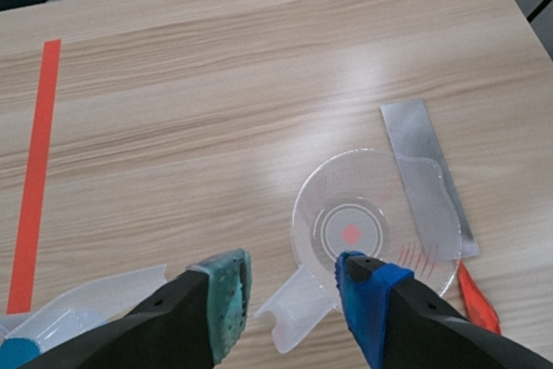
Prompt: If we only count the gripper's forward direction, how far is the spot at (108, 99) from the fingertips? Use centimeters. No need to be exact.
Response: 20

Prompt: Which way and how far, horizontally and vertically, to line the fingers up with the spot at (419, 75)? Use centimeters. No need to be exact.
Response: 13 right; 8 up

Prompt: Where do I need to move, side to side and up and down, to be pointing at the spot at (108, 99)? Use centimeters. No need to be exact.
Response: 20 left; 5 up

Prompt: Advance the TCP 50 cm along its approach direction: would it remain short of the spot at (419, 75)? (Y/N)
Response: N

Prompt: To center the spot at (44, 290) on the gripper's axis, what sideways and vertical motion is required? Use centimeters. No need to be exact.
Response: 22 left; 10 down

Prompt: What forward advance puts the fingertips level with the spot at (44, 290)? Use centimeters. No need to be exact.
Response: 11

